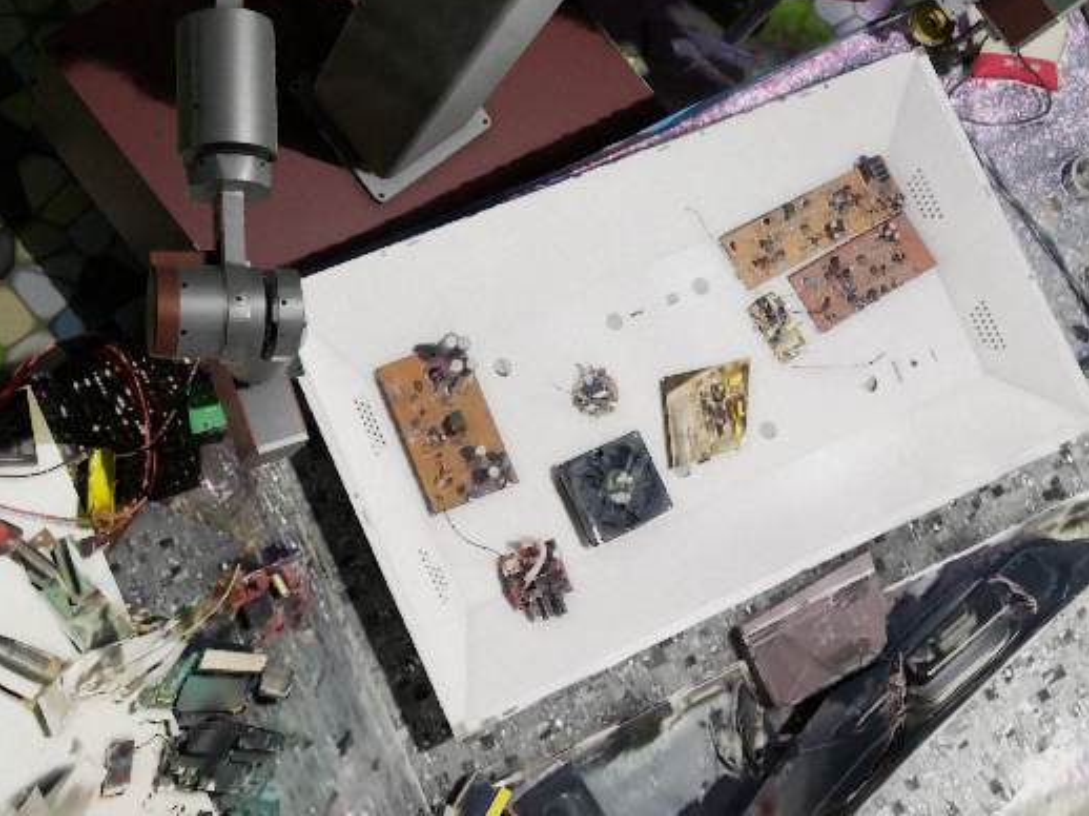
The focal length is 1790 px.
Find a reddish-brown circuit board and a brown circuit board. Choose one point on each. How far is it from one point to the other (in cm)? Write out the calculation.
Reddish-brown circuit board: at (839, 278), depth: about 177.0 cm
Brown circuit board: at (440, 423), depth: about 162.5 cm
Gap across the image: about 41.5 cm
Depth gap = 177.0 - 162.5 = 14.5 cm
Straight-line distance = sqrt(gap across the image^2 + depth gap^2) = sqrt(41.5^2 + 14.5^2) = 44.0 cm
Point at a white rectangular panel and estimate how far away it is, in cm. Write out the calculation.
Pixel: (865, 474)
Edge pixels: (584, 172), (782, 582)
Size in pixels = sqrt((782 - 584)^2 + (582 - 172)^2) = 455 px
True size: about 41.9 cm
Depth = focal length * true size / size in pixels = 1790 * 41.9 / 455 = 164.8 cm
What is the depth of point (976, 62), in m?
1.861
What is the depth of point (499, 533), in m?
1.624
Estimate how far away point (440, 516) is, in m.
1.613
